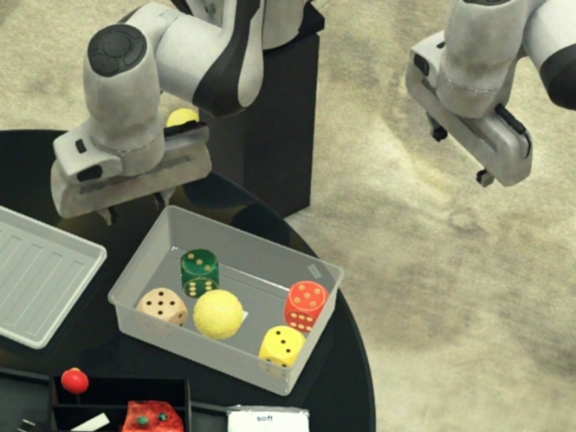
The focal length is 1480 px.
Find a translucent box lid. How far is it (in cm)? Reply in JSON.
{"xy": [16, 285], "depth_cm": 198.3}
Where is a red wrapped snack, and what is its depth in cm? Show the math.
Pixel: (158, 422)
Endpoints: (125, 421), (181, 421)
Size in the image = 181 - 125 = 56 px
Real size ~ 6.6 cm
Distance from the camera = focal length * real size / size in the image = 1480 * 6.6 / 56 = 174.4 cm
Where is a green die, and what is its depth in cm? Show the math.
Pixel: (201, 277)
Endpoints: (181, 274), (219, 272)
Size in the image = sqrt((219 - 181)**2 + (274 - 272)**2) = 38 px
Real size ~ 5.0 cm
Distance from the camera = focal length * real size / size in the image = 1480 * 5.0 / 38 = 194.7 cm
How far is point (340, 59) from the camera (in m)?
2.85
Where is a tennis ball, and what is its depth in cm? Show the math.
Pixel: (223, 305)
Endpoints: (196, 304), (239, 325)
Size in the image = sqrt((239 - 196)**2 + (325 - 304)**2) = 48 px
Real size ~ 6.2 cm
Distance from the camera = focal length * real size / size in the image = 1480 * 6.2 / 48 = 191.2 cm
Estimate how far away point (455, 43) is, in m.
1.65
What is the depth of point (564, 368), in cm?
243.4
